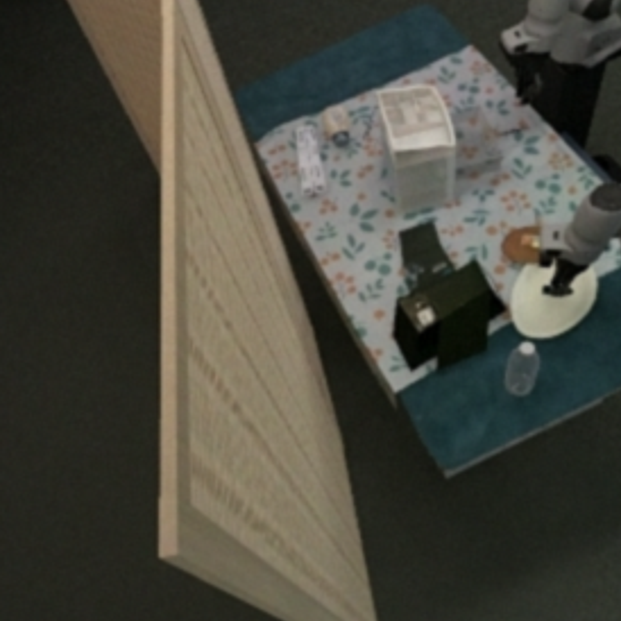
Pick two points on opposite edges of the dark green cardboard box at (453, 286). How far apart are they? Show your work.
True size ~ 23.7 cm
Edges: (394, 311), (487, 272)
Size in pixels = sqrt((487 - 394)**2 + (311 - 272)**2) = 101 px
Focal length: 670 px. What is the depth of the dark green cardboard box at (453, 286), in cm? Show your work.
Distance = focal length * true size / size in pixels = 670 * 23.7 / 101 = 157.2 cm
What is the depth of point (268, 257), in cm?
129.4
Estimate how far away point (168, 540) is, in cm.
51.4
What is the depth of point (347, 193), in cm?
190.1
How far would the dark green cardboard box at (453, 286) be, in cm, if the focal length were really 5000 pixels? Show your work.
Distance = focal length * true size / size in pixels = 5000 * 23.7 / 101 = 1173.3 cm
